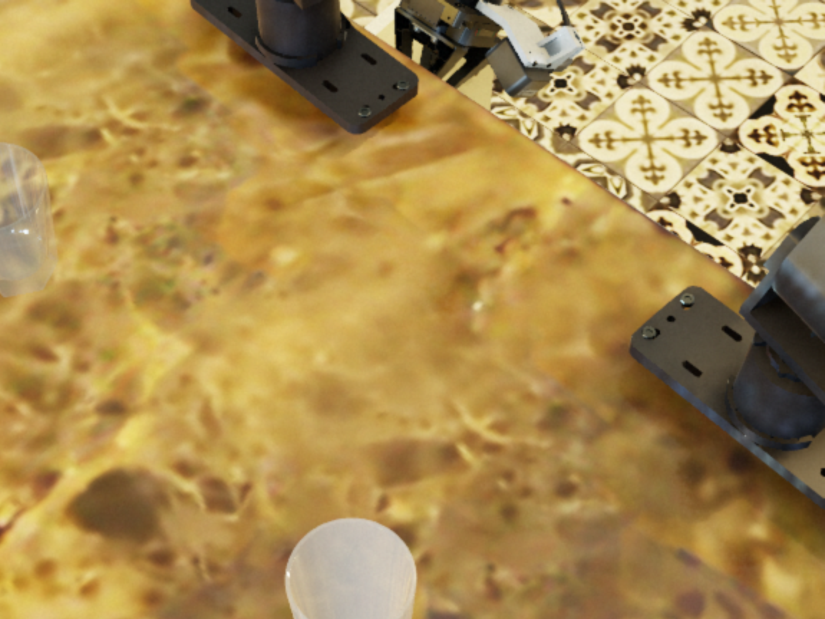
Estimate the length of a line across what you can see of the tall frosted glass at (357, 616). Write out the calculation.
True size ≈ 6.0 cm
Endpoints: (293, 616), (411, 616)
Size in pixels = 411 − 293 = 118 px
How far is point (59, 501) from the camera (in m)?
0.827
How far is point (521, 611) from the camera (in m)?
0.784
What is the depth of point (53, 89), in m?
1.005
